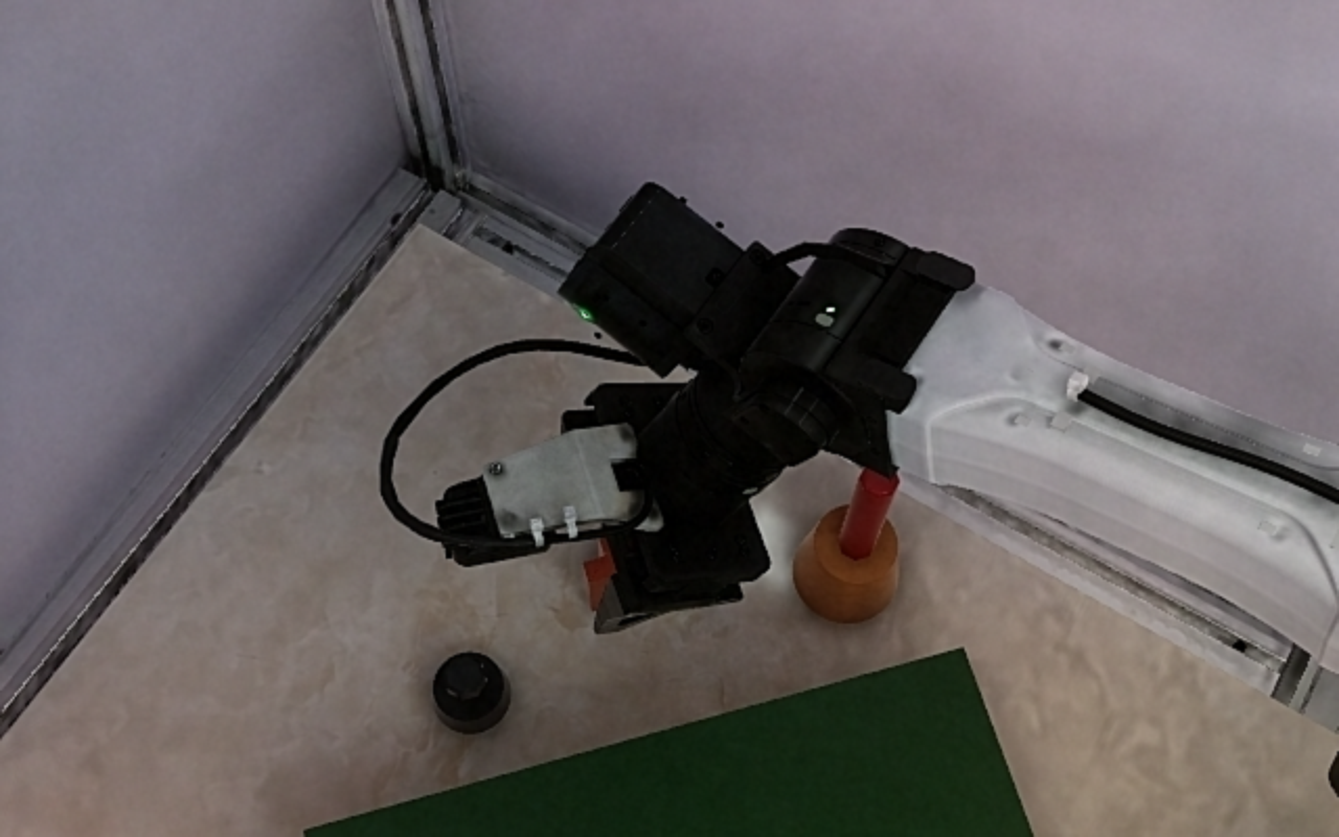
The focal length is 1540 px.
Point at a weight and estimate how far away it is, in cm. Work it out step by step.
Pixel: (465, 691)
Endpoints: (433, 693), (509, 693)
Apparent size = 509 - 433 = 76 px
Physical size: about 4.3 cm
Depth = focal length * physical size / apparent size = 1540 * 4.3 / 76 = 87.1 cm
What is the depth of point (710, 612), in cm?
91.7
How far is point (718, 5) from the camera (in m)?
0.80
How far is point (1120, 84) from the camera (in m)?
0.69
